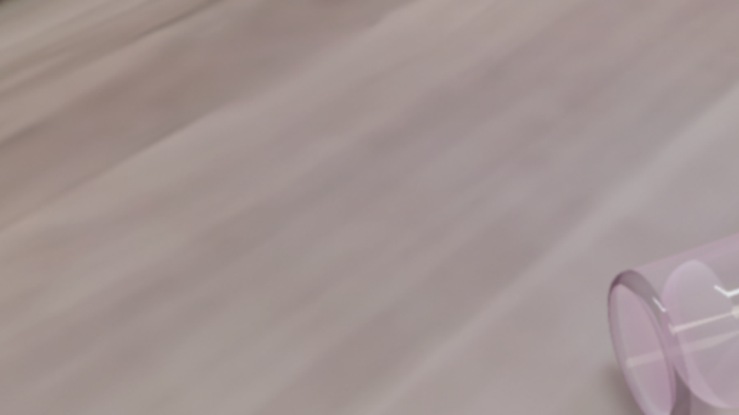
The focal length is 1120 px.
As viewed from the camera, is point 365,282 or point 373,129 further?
point 373,129

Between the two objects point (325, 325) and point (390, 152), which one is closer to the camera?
point (325, 325)

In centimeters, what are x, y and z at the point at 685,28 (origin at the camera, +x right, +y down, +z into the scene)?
(7.3, -4.2, 25.9)

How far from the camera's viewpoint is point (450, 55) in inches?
9.95

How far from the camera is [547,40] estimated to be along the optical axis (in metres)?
0.257

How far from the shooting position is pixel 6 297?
19.1cm

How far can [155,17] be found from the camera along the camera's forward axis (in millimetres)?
272

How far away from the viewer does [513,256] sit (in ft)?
0.640

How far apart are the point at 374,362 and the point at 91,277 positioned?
5.4 cm

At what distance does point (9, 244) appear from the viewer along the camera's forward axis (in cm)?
20.3

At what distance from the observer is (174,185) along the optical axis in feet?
0.708

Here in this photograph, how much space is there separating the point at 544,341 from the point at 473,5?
11.8 centimetres

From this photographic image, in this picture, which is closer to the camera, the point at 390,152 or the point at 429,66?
the point at 390,152

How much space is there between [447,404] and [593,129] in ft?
0.267

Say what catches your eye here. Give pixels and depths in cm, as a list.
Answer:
- clear shot glass (696, 328): 14.7 cm

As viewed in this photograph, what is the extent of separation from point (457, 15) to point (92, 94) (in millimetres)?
87

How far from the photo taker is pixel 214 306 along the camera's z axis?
18.7 centimetres

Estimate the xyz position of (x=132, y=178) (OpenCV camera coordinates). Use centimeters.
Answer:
(-4.6, -0.6, 21.8)
